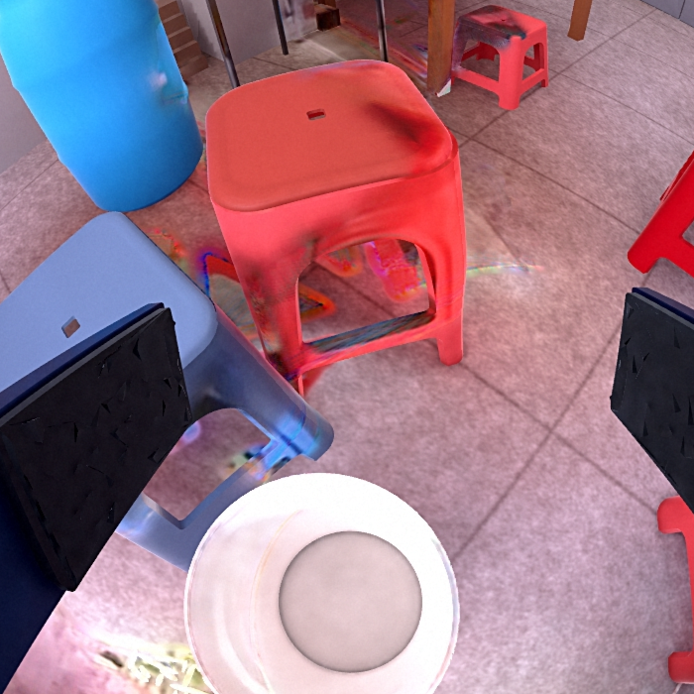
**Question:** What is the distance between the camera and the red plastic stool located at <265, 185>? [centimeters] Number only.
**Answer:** 50.2

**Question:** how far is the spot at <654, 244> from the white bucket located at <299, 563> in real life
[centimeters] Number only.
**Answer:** 96.9

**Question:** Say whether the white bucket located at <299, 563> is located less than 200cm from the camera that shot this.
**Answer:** Yes.

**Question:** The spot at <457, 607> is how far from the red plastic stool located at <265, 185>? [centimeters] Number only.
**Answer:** 48.6

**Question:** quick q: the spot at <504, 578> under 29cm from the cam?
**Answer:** No.

